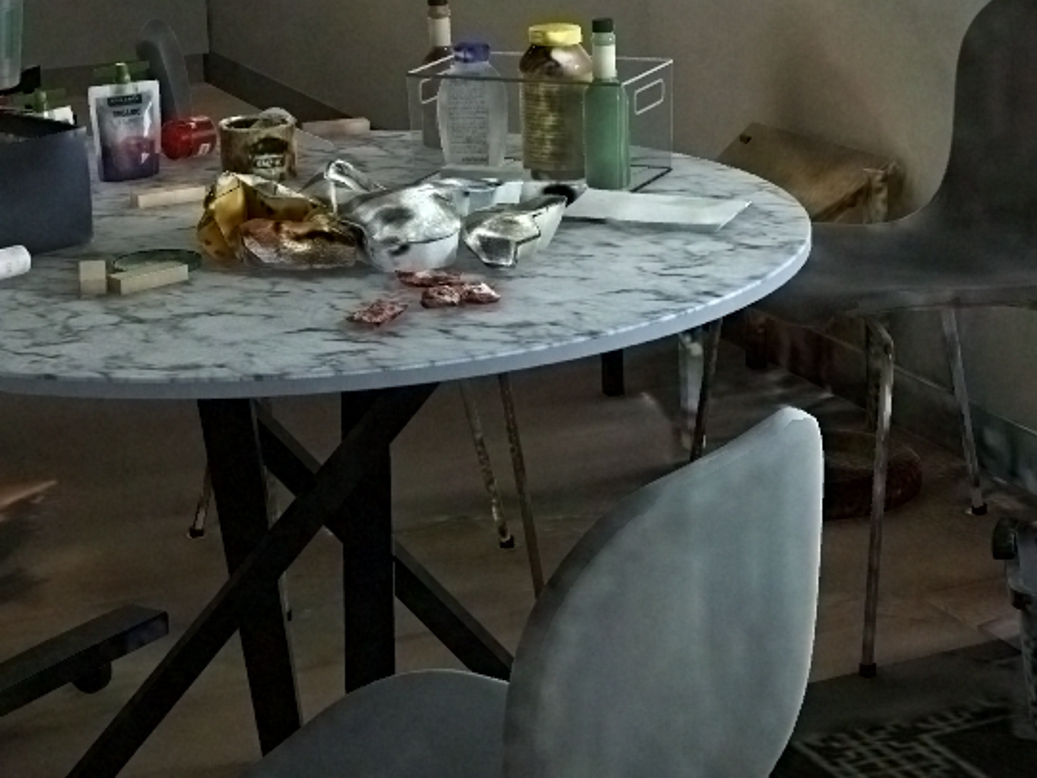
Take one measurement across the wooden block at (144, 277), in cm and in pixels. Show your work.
Actual size ≈ 7.9 cm
Edge pixels: (107, 286), (187, 268)
Apparent size = √((187 - 107)² + (286 - 268)²) = 82 px
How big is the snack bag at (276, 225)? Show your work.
Actual size ≈ 14.6 cm
Edge pixels: (205, 210), (356, 243)
Apparent size = √((356 - 205)² + (243 - 210)²) = 155 px
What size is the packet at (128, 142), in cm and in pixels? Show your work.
Actual size ≈ 10.5 cm
Edge pixels: (122, 84), (133, 179)
Apparent size = √((133 - 122)² + (179 - 84)²) = 96 px
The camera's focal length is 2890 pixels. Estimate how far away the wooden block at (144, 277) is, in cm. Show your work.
Depth = focal length · actual size / apparent size = 2890 · 7.9 / 82 = 278.4 cm
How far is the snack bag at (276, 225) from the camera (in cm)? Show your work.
Depth = focal length · actual size / apparent size = 2890 · 14.6 / 155 = 272.2 cm
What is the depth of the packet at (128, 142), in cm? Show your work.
Depth = focal length · actual size / apparent size = 2890 · 10.5 / 96 = 316.1 cm
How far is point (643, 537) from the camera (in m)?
1.93
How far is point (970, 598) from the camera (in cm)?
391.7
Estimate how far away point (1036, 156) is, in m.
3.99
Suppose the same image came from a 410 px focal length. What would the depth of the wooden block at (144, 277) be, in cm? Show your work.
Depth = focal length · actual size / apparent size = 410 · 7.9 / 82 = 39.5 cm
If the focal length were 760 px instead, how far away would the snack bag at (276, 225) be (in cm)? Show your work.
Depth = focal length · actual size / apparent size = 760 · 14.6 / 155 = 71.6 cm
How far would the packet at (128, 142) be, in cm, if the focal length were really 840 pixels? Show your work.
Depth = focal length · actual size / apparent size = 840 · 10.5 / 96 = 91.9 cm
